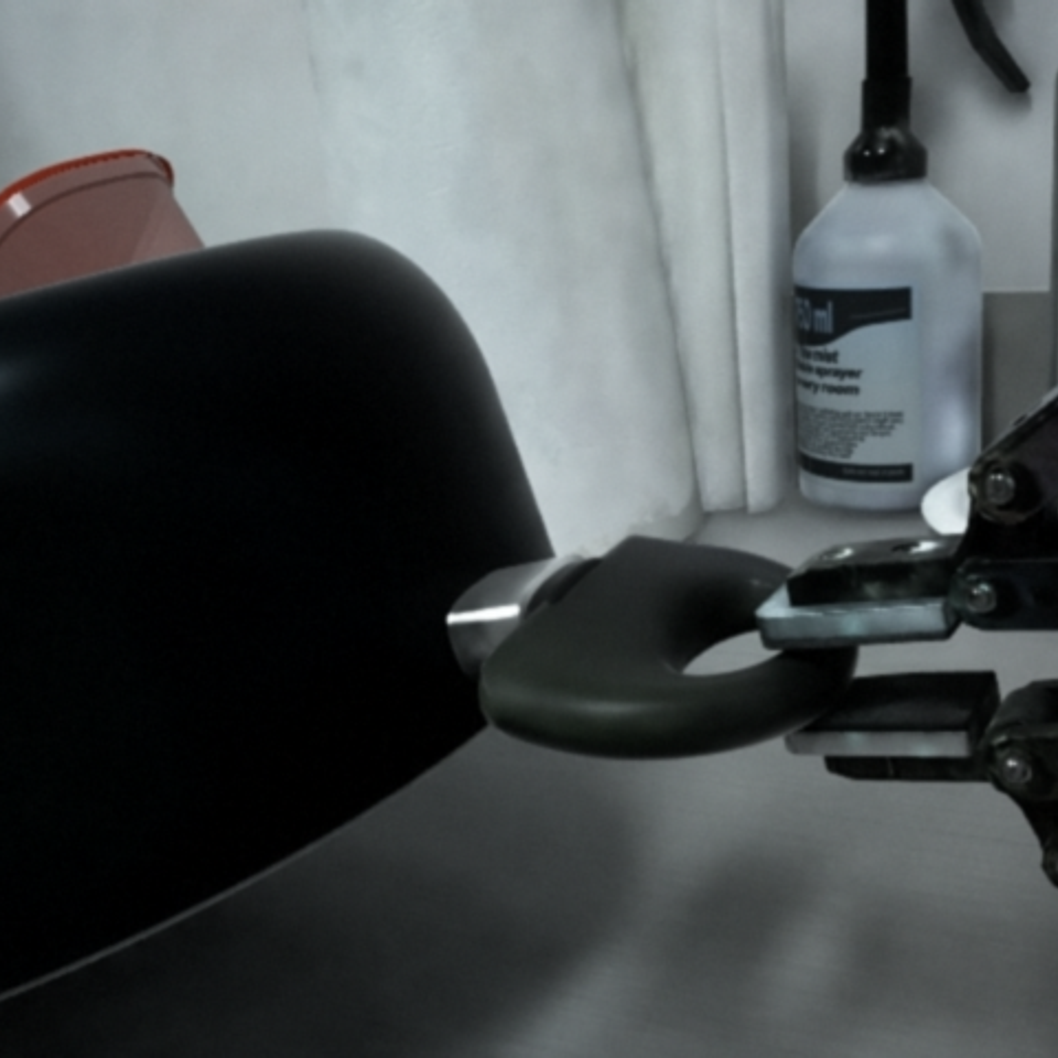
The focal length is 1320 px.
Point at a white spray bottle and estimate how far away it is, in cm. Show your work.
Pixel: (873, 329)
Opposite edges: (793, 256), (982, 256)
Apparent size = 982 - 793 = 189 px
Actual size ~ 9.3 cm
Depth = focal length * actual size / apparent size = 1320 * 9.3 / 189 = 65.0 cm
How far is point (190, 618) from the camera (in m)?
0.220
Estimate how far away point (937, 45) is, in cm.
71.2
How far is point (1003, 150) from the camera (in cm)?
71.4
